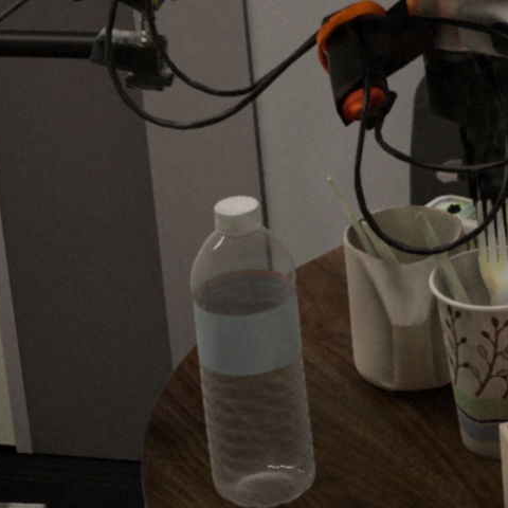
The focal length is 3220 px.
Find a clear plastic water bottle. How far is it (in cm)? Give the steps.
Pixel: (259, 428)
Endpoints: (200, 370), (302, 360)
Size in pixels = sqrt((302 - 200)^2 + (370 - 360)^2) = 102 px
Actual size: about 6.4 cm
Depth = focal length * actual size / size in pixels = 3220 * 6.4 / 102 = 202.0 cm
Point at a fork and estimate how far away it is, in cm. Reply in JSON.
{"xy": [500, 293], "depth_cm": 203.6}
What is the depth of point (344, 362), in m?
2.177
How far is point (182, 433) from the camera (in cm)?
210.6
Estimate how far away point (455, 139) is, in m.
3.448
